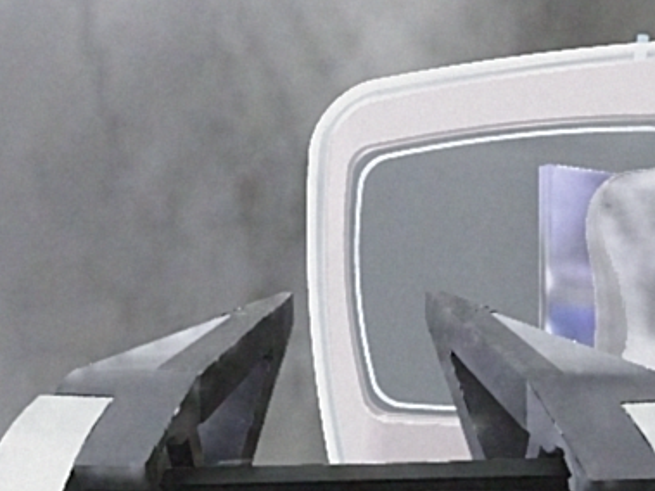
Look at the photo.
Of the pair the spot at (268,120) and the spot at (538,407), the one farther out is the spot at (268,120).
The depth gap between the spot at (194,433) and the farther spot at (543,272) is 4.9 inches.
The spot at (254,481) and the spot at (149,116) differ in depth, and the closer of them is the spot at (254,481).
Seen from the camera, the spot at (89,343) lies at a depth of 9.4 inches.
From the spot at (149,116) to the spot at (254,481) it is 7.5 inches.
